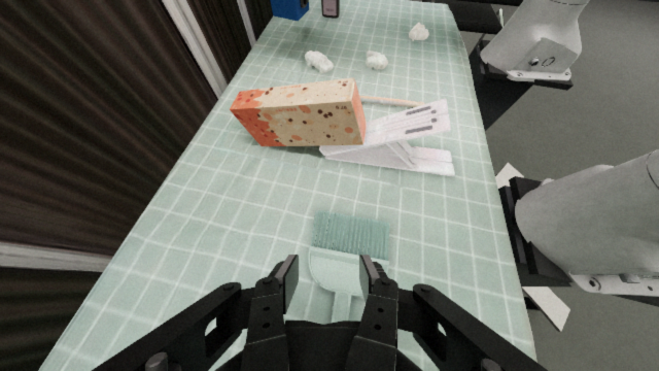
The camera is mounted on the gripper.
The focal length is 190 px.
distance camera to the wooden stick located at (405, 103) - 44.3 cm.
more distant: the surface at (319, 239) or the crumpled tissue located at (326, 65) - The crumpled tissue located at (326, 65).
farther target (the surface at (534, 305), the surface at (332, 270)) - The surface at (534, 305).
sensor-to-speckled box located at (269, 121) distance - 32.0 cm.
the surface at (585, 248) distance to camera - 25.0 cm.
closest to lens, the surface at (362, 99) or the surface at (604, 223) - The surface at (604, 223).
